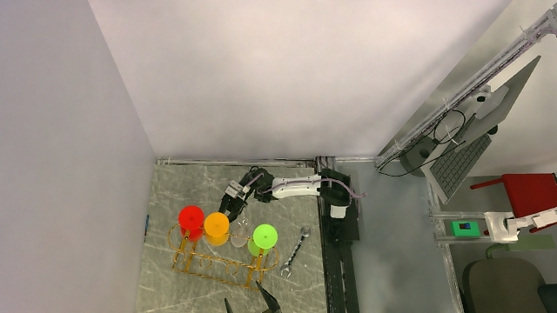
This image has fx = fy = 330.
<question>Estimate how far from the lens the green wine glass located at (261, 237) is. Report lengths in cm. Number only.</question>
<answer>101.9</answer>
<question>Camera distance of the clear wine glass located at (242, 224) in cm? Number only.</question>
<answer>102.3</answer>
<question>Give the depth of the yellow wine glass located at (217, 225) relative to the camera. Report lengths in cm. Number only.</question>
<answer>101.6</answer>
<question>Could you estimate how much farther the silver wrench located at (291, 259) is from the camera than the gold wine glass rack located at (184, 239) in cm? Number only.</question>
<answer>34.5</answer>
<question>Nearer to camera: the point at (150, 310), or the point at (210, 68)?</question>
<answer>point at (210, 68)</answer>
